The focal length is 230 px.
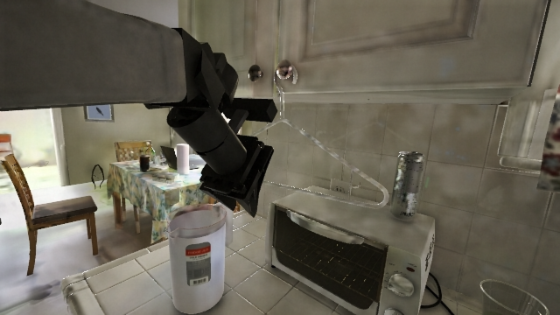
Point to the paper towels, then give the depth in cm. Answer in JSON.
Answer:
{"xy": [181, 150], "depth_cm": 210.8}

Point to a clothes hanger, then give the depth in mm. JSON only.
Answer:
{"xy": [311, 193], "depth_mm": 442}

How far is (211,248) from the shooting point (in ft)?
1.57

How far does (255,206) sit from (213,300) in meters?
0.29

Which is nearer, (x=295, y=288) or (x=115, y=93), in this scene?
(x=115, y=93)

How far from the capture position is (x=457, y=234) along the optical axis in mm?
567

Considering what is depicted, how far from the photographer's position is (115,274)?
1.962 feet

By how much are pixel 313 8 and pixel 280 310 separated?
628 mm

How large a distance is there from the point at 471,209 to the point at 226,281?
2.079 feet

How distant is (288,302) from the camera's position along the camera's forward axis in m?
0.54

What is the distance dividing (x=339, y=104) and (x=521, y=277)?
595 mm

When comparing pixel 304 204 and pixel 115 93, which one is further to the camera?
pixel 304 204

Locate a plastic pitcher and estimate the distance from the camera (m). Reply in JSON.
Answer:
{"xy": [192, 268], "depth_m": 0.466}

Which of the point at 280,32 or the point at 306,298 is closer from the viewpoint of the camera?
the point at 280,32

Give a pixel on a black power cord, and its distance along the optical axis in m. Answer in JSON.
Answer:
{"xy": [423, 307], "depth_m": 0.534}

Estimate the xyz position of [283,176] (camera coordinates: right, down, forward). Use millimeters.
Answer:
(12, 74, 893)

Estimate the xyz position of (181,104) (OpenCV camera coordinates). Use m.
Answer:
(-0.104, -0.056, 0.240)

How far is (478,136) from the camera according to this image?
1.713 ft

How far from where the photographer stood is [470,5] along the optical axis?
287mm

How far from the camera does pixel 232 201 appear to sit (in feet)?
1.32

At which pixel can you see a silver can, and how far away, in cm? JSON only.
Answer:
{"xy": [416, 164], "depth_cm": 50.8}

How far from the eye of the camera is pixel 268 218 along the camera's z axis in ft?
2.01
